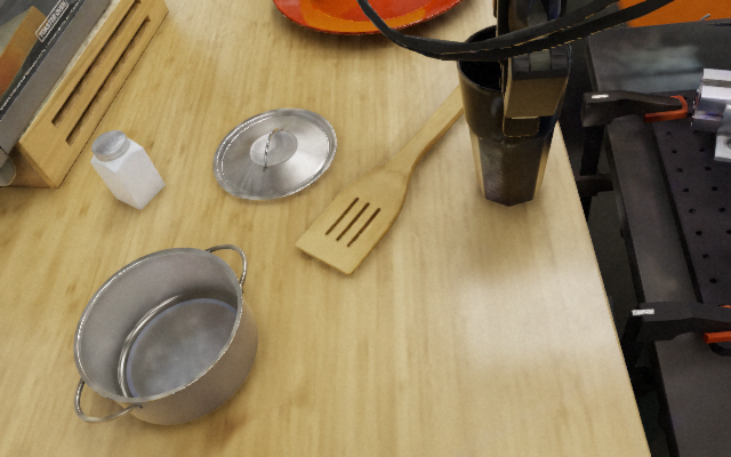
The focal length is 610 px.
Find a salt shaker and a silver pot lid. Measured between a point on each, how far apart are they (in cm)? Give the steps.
Salt shaker: at (119, 175), depth ≈ 53.6 cm
Silver pot lid: at (274, 153), depth ≈ 58.8 cm
Gap in the image plane ≈ 13.0 cm
Depth gap = 58.8 − 53.6 = 5.2 cm
Straight-line distance = √(gap in the image plane² + depth gap²) = √(13.0² + 5.2²) = 14.0 cm
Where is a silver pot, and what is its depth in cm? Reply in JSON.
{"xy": [175, 359], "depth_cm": 46.6}
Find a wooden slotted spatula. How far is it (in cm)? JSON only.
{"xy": [371, 217], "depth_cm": 51.6}
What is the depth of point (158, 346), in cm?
47.5
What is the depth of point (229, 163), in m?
0.587
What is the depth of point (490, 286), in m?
0.463
